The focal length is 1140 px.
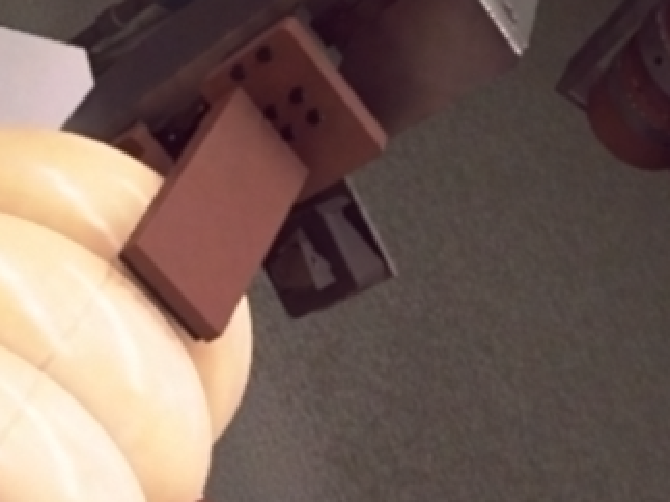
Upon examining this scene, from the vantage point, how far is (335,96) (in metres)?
0.264

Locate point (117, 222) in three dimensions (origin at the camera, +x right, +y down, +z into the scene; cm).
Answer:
(-4.6, -0.6, 23.8)

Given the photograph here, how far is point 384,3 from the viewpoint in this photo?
0.260 meters

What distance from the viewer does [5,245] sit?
0.217 metres

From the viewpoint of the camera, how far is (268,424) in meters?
1.641

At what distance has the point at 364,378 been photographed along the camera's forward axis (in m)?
1.854

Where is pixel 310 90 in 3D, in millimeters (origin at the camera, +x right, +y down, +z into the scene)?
(-6, -36, 265)

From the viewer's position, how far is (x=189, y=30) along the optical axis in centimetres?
32.5

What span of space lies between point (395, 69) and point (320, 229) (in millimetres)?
45

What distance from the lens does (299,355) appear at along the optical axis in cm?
177.4

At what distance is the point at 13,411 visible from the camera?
19.2 cm

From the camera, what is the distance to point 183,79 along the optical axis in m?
0.287

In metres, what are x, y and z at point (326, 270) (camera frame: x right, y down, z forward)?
(-0.002, 0.005, 0.293)
